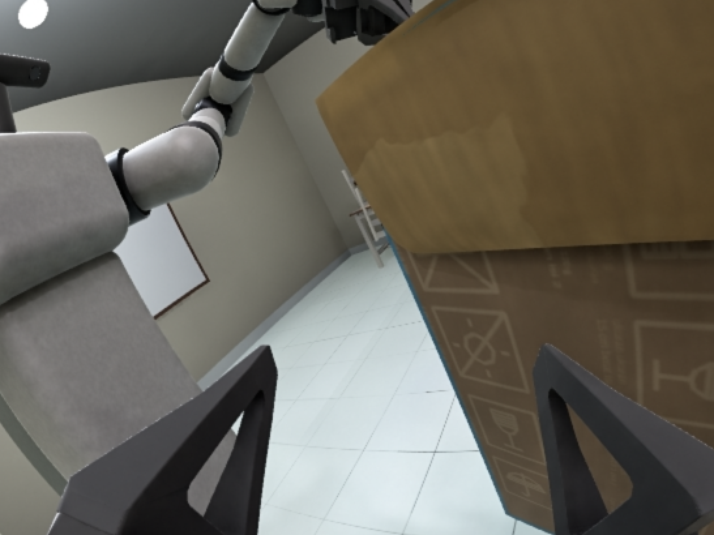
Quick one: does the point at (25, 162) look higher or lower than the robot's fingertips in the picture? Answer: Higher.
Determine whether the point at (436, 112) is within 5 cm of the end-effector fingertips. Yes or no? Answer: No.
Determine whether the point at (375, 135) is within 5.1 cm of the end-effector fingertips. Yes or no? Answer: No.
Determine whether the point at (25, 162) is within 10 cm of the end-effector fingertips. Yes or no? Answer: No.
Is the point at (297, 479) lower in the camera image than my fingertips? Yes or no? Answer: Yes.
